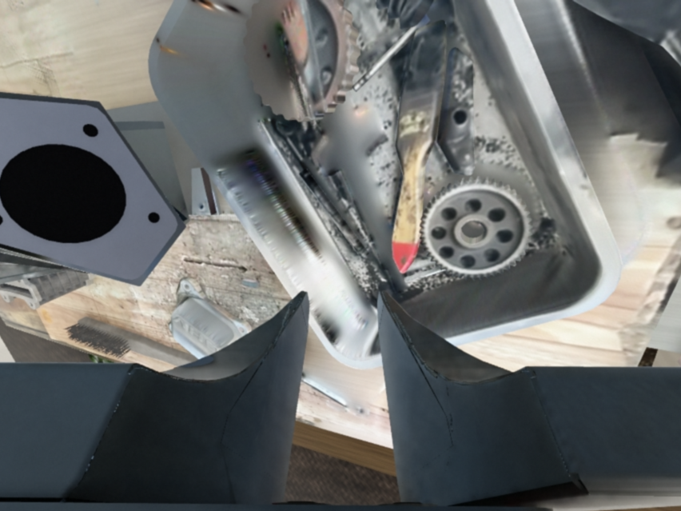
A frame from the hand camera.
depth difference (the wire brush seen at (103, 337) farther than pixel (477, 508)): 44.9 centimetres
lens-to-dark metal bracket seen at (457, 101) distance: 19.8 centimetres
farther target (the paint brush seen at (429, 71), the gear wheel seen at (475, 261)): the gear wheel
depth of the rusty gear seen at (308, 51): 21.5 centimetres
